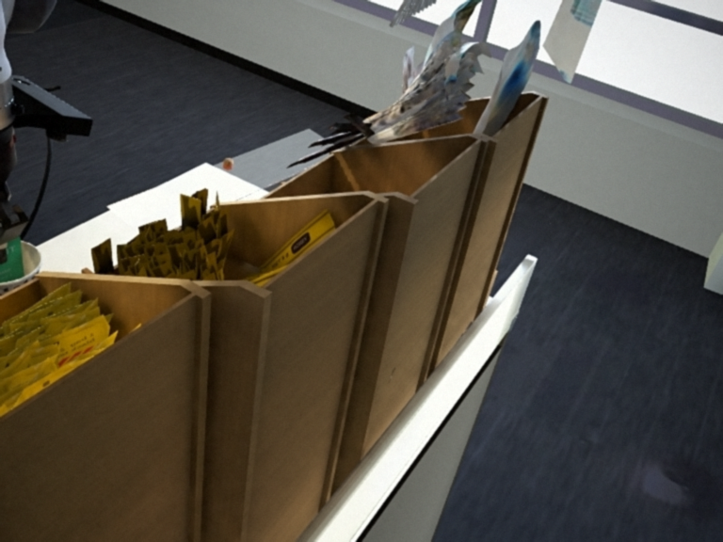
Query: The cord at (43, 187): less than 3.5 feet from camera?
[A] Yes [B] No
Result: B
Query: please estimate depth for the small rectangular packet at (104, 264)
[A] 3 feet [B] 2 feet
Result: B
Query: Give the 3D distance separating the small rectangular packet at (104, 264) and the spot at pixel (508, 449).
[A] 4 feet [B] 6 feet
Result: B
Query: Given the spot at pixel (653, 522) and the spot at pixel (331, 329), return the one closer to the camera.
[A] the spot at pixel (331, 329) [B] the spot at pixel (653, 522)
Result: A
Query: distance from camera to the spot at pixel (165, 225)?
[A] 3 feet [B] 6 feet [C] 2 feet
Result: C
